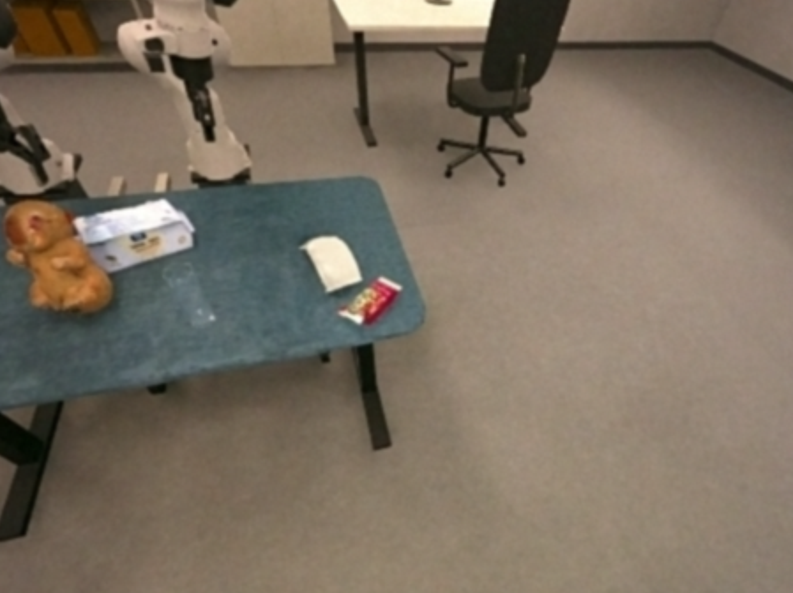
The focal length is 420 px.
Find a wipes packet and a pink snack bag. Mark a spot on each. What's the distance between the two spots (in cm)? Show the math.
Wipes packet: at (105, 232), depth: about 98.4 cm
Pink snack bag: at (382, 288), depth: about 101.0 cm
Difference across the image: about 65.8 cm
Depth difference = 101.0 - 98.4 = 2.6 cm
Distance = sqrt(difference across the image^2 + depth difference^2) = sqrt(65.8^2 + 2.6^2) = 65.9 cm
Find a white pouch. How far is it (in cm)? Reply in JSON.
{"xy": [336, 267], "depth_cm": 104.5}
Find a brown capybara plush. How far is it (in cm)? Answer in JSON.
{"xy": [62, 263], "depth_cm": 83.8}
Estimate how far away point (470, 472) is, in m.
1.558
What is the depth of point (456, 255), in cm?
235.1
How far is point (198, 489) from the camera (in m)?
1.442
